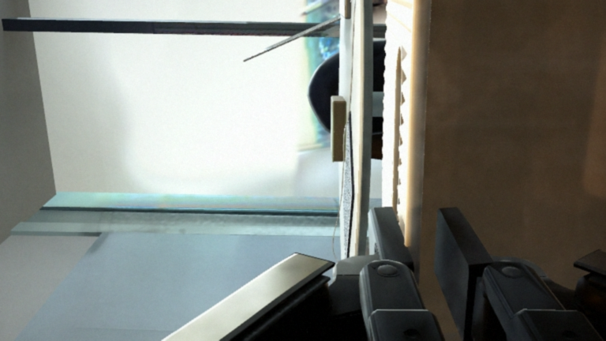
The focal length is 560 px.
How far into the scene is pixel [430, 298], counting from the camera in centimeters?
About 32.0 cm
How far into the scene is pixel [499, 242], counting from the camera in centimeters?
About 30.8 cm
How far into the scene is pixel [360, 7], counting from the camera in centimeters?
About 85.7 cm
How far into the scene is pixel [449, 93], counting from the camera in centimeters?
About 28.3 cm
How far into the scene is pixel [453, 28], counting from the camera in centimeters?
About 27.3 cm
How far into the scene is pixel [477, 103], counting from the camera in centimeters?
About 28.4 cm
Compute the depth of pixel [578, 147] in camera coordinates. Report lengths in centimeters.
About 29.0 cm
